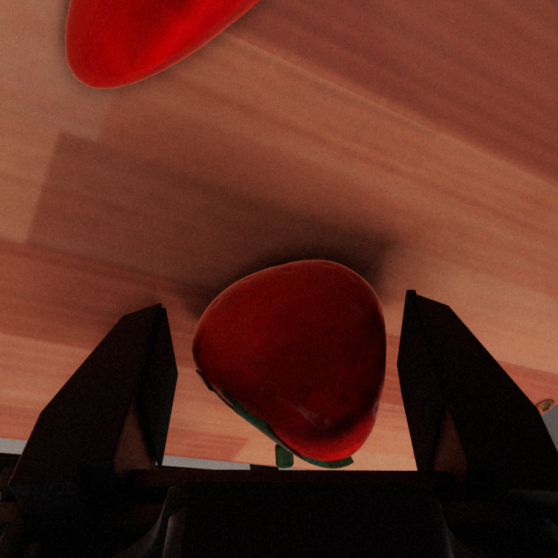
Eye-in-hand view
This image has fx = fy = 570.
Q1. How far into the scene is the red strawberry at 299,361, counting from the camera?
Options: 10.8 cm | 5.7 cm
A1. 10.8 cm

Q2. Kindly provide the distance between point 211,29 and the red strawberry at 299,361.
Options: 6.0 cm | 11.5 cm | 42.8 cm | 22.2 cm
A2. 6.0 cm

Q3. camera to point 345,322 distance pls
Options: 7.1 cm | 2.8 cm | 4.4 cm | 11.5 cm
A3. 11.5 cm

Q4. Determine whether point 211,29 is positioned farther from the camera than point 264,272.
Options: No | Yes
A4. No

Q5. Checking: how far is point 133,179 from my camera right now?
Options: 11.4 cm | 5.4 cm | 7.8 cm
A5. 11.4 cm

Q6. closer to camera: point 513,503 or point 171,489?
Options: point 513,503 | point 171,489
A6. point 171,489

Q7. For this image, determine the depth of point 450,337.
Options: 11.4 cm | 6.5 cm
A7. 11.4 cm

